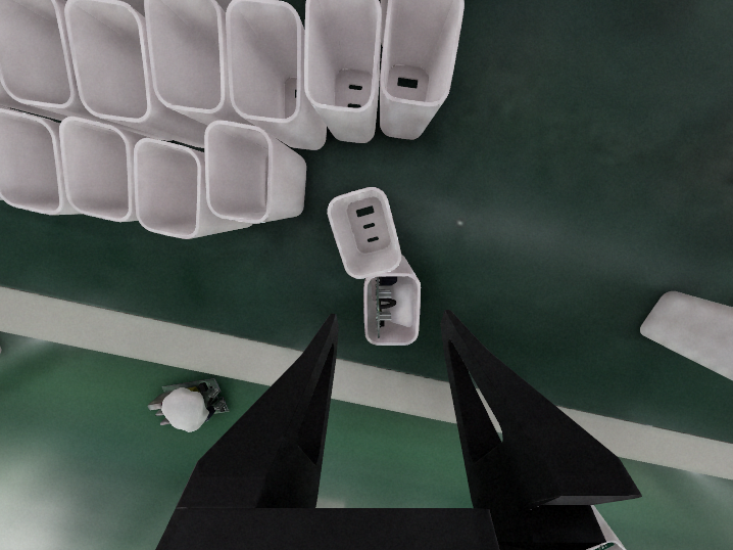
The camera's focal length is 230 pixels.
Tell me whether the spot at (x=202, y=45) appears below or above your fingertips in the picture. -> above
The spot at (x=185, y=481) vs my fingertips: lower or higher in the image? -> lower
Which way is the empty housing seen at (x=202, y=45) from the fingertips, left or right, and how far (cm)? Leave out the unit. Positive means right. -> -9.4
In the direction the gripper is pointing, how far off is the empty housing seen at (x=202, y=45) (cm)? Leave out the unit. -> 7.9
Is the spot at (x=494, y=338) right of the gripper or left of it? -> right
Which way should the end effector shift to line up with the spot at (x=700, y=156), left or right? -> right
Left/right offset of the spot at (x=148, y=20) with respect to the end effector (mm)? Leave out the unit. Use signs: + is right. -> -97
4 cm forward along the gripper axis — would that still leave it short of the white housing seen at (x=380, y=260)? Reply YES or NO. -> NO
